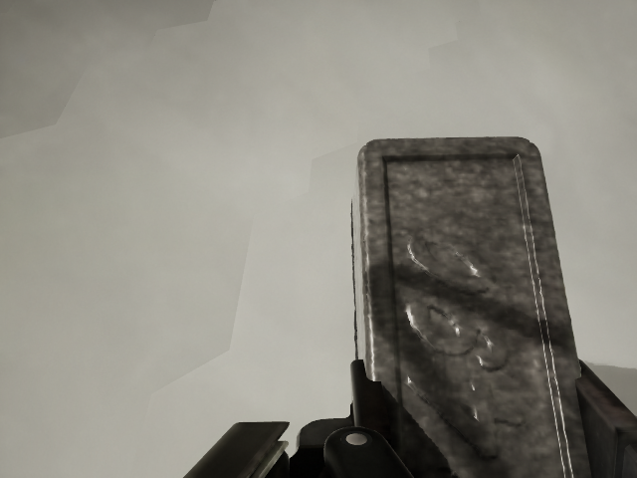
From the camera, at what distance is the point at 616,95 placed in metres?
0.495

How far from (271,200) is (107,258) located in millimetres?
84

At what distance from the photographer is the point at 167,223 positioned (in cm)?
28.6

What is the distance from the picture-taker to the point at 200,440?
8.98 inches

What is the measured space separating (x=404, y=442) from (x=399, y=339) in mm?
24

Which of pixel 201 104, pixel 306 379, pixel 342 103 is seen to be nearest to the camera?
pixel 306 379

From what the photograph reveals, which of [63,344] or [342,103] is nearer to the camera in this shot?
[63,344]

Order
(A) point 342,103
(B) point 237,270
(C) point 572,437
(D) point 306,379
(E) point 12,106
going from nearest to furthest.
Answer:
(C) point 572,437 → (D) point 306,379 → (B) point 237,270 → (E) point 12,106 → (A) point 342,103

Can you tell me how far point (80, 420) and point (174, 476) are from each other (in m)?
0.037

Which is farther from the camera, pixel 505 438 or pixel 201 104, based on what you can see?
pixel 201 104

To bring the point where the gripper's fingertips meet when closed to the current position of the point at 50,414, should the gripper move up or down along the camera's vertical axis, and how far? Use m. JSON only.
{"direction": "down", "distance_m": 0.021}

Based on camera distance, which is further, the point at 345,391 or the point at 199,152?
the point at 199,152

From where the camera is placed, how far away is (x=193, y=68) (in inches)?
14.24

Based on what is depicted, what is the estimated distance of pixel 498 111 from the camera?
0.429m

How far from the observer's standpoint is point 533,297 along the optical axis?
0.159 meters

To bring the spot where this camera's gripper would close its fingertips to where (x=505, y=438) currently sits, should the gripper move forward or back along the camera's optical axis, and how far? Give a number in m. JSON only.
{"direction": "back", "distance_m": 0.023}

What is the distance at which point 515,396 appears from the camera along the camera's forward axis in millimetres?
149

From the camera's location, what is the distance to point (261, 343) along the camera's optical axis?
0.856 feet

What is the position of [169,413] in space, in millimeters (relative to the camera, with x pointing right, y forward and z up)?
(-53, 231, -62)

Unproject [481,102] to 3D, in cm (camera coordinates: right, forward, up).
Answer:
(10.8, 43.0, 9.1)

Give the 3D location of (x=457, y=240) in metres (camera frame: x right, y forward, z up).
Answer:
(0.036, 0.166, 0.000)

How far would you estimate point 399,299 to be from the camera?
16.0 cm

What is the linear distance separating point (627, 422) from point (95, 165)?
24.3 cm

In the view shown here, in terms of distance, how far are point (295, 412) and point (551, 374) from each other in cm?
12.0

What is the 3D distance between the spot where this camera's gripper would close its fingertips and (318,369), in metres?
0.101

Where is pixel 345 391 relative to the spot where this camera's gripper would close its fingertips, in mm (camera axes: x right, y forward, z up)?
(-26, 90, -23)

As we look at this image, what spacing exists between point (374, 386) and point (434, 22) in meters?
0.395
